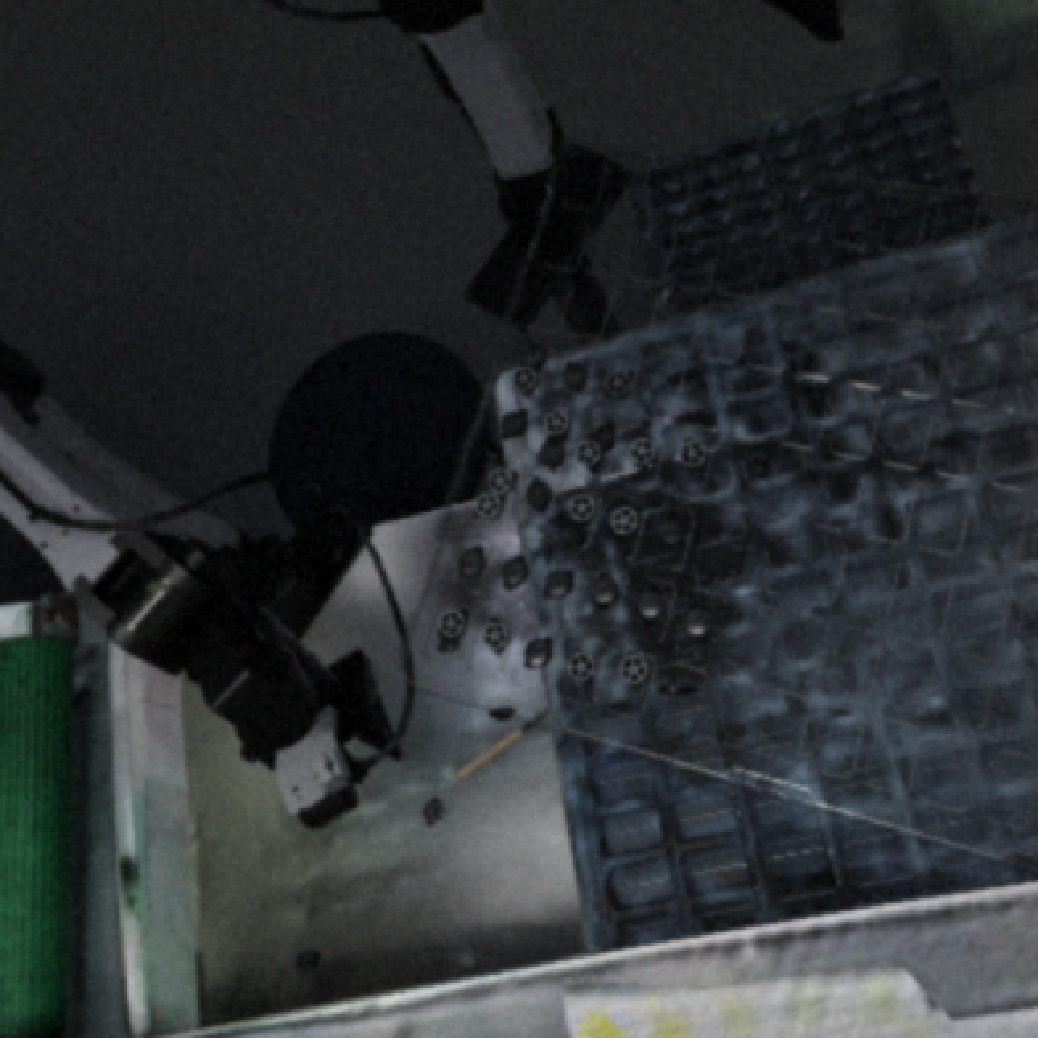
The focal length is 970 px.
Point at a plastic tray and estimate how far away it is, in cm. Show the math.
Pixel: (880, 476)
Edge pixels: (822, 813), (913, 184)
Apparent size = √((913 − 822)² + (813 − 184)²) = 636 px
Physical size ≈ 42.6 cm
Distance = focal length × physical size / apparent size = 970 × 42.6 / 636 = 65.0 cm
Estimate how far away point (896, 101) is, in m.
1.305
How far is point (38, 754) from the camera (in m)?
0.839
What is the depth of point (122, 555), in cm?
67.0
